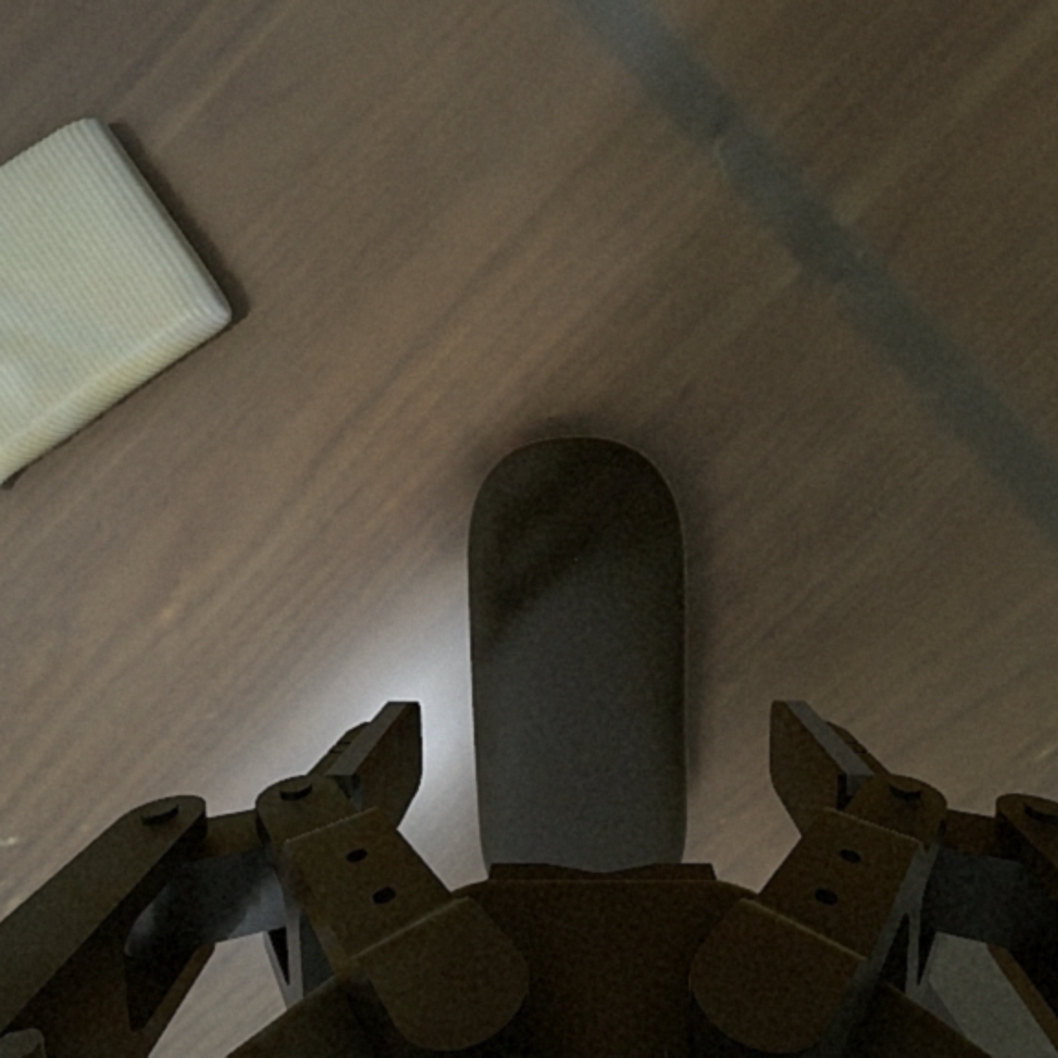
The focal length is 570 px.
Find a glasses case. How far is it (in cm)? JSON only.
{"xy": [581, 548], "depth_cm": 16.9}
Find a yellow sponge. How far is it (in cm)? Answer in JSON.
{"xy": [48, 292], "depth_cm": 17.8}
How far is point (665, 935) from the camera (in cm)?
6.7
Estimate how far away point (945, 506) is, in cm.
20.3
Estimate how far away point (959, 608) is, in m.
0.207
